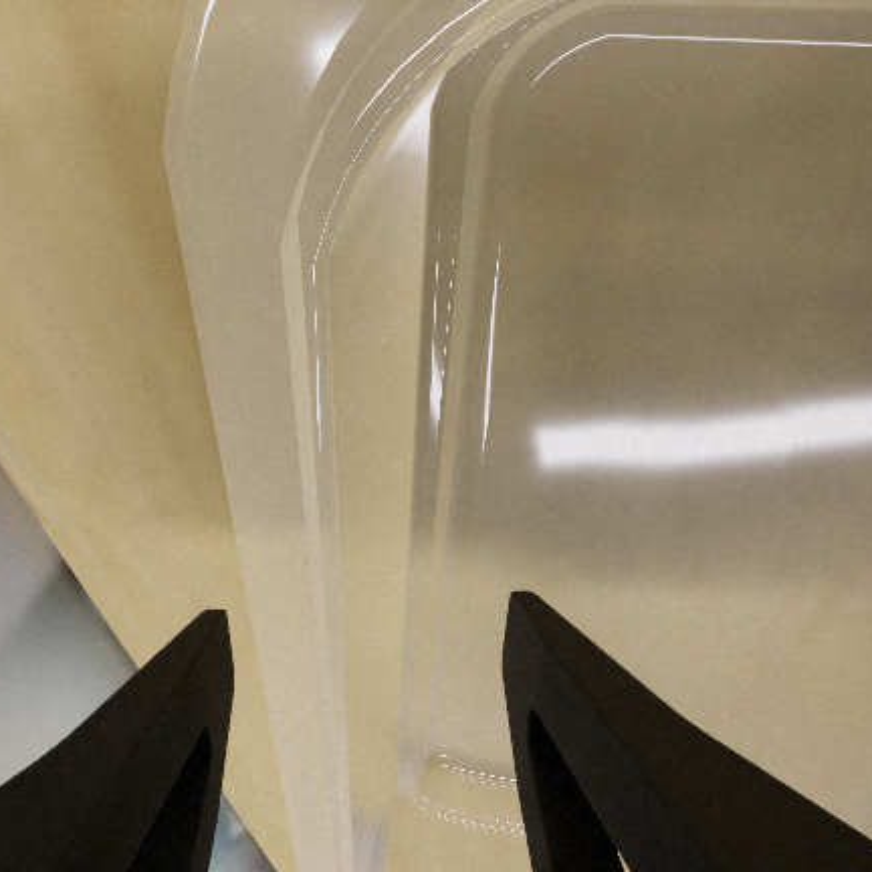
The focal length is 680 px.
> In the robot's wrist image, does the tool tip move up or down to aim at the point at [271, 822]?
Down, in the image.
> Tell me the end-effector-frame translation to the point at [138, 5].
Looks like 26 millimeters to the left, 76 millimeters up and 21 millimeters forward.
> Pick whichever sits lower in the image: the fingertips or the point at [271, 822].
The point at [271, 822] is lower in the image.
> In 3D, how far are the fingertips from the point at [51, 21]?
Looks like 87 millimeters.
